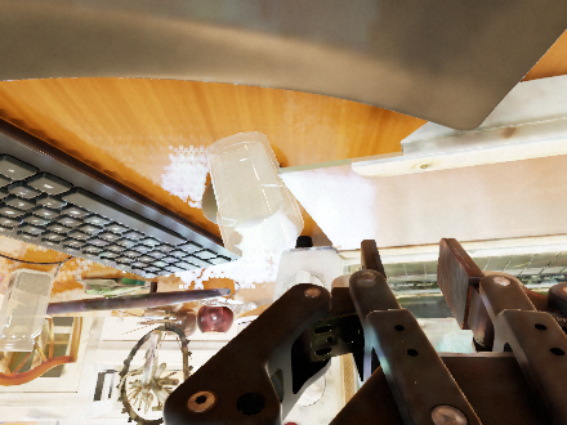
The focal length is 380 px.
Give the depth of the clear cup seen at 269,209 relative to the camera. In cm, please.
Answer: 21.7 centimetres
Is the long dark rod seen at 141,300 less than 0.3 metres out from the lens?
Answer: No
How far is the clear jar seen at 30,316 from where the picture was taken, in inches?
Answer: 21.0 inches
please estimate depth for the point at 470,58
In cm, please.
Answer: 14.2 centimetres
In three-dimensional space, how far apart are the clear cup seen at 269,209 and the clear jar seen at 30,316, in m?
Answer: 0.473 metres
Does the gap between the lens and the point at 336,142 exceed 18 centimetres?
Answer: Yes
